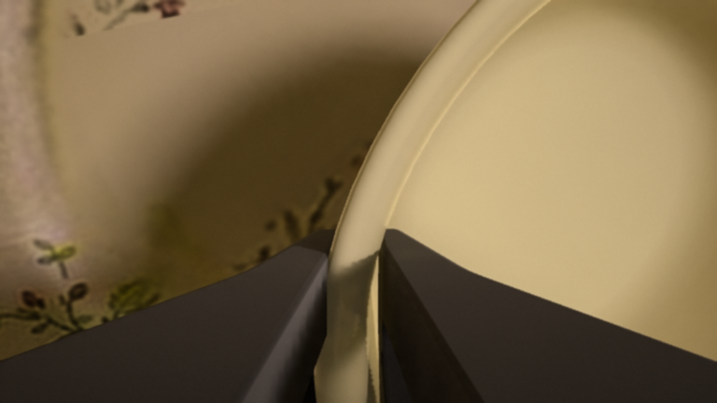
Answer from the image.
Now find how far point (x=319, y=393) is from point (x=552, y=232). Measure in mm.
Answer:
The distance from point (x=552, y=232) to point (x=319, y=393) is 66 millimeters.
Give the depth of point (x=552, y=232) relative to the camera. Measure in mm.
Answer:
Along the camera's viewing axis, point (x=552, y=232) is 137 millimeters out.
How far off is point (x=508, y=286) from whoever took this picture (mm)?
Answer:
Measured from the camera, point (x=508, y=286) is 64 millimeters away.
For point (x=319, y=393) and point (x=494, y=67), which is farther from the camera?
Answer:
Between point (x=319, y=393) and point (x=494, y=67), the more distant from the lens is point (x=494, y=67).
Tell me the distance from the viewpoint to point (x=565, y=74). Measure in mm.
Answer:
Point (x=565, y=74) sits 125 millimeters from the camera.
